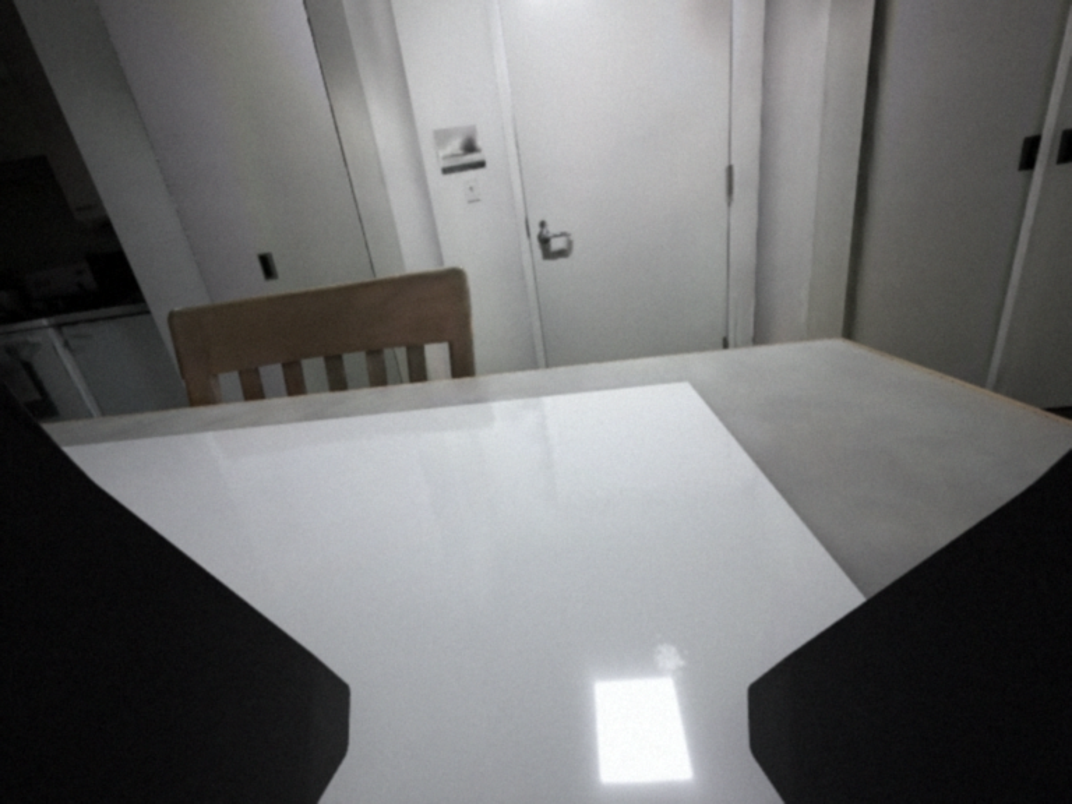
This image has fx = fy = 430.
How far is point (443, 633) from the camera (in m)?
0.159
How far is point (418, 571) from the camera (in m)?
0.193
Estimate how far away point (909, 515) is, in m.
0.190
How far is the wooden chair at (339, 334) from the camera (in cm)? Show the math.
Physical size ≈ 42.5 cm
Opposite edges: (175, 353), (473, 320)
Apparent size = √((473 - 175)² + (353 - 320)²) = 300 px
Distance from the camera = focal length × physical size / apparent size = 430 × 42.5 / 300 = 60.9 cm
